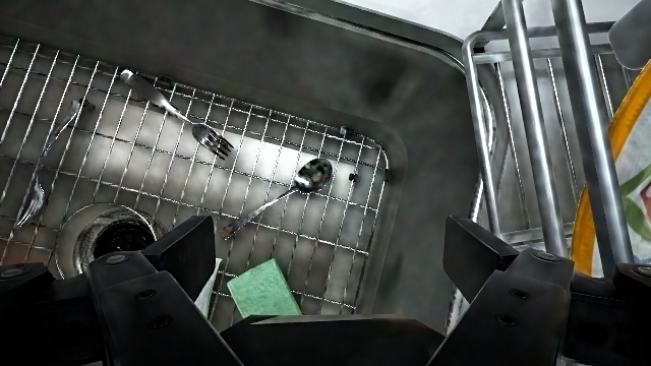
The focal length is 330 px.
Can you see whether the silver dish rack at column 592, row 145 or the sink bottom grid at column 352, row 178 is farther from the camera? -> the sink bottom grid
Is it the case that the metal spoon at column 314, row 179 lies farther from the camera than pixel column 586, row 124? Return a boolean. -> true
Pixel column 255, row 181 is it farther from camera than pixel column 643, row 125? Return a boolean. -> true
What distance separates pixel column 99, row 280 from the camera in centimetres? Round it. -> 7 centimeters
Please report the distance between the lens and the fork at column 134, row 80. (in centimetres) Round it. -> 45 centimeters
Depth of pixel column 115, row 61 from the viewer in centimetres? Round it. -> 46 centimeters
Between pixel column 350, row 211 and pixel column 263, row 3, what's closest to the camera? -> pixel column 263, row 3
